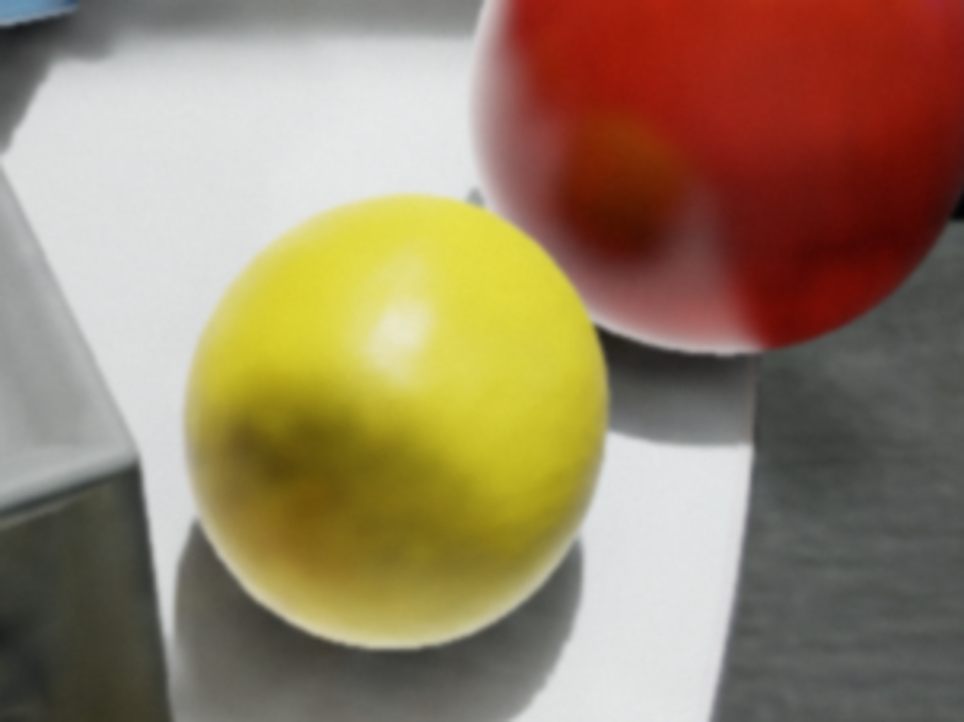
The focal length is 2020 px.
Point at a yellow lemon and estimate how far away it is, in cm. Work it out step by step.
Location: (383, 507)
Opposite edges: (394, 194), (394, 648)
Apparent size = 648 - 194 = 454 px
Real size ~ 5.5 cm
Depth = focal length * real size / apparent size = 2020 * 5.5 / 454 = 24.5 cm
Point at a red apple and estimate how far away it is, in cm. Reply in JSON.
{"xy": [822, 4], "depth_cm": 26.0}
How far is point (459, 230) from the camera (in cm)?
24.8
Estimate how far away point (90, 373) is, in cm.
15.4
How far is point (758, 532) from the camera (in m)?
1.211
